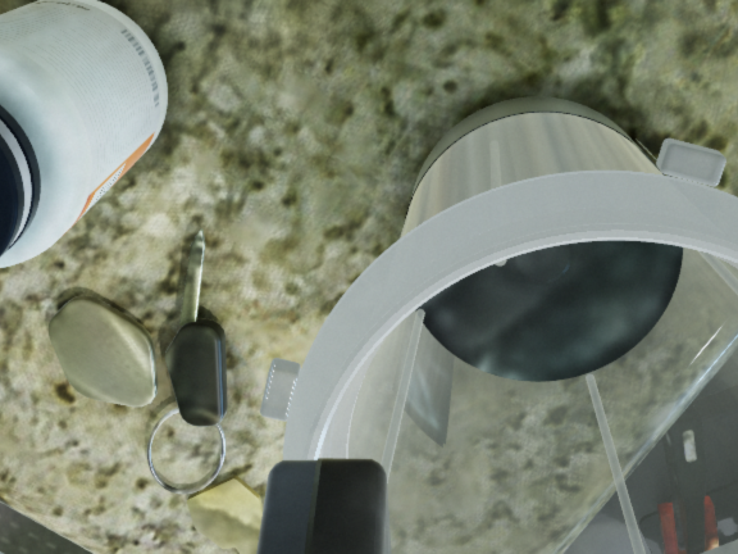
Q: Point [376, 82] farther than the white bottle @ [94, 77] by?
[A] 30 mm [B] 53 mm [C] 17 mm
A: B
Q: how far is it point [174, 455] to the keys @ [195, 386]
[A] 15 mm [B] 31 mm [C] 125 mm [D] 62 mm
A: B
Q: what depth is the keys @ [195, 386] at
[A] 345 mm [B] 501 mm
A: A
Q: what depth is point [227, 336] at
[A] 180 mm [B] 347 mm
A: B
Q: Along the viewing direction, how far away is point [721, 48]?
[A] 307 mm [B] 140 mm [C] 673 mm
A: A
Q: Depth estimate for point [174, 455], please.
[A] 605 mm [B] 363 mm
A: B
